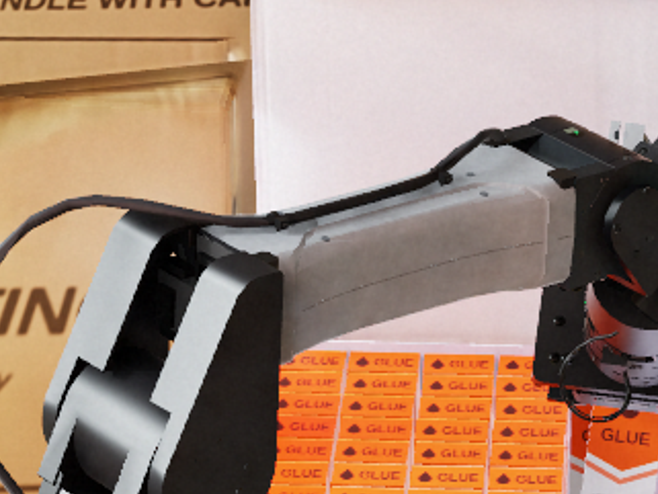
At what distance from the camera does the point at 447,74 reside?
2.357 m

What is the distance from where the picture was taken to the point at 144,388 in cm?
198.9

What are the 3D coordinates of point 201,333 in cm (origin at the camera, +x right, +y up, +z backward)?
(-5.5, -3.7, -195.8)

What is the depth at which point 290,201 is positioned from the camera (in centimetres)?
238.5

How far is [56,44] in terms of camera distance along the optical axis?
2377 millimetres

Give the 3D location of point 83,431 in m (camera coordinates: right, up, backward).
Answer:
(-0.108, -0.081, -2.001)

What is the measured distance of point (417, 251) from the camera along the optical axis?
6.675 ft

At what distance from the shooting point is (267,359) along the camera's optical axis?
1972 mm

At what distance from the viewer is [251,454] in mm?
1985

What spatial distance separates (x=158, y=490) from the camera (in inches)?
77.19

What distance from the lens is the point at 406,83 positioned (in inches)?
92.91

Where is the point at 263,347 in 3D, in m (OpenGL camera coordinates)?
(-0.028, -0.043, -1.967)
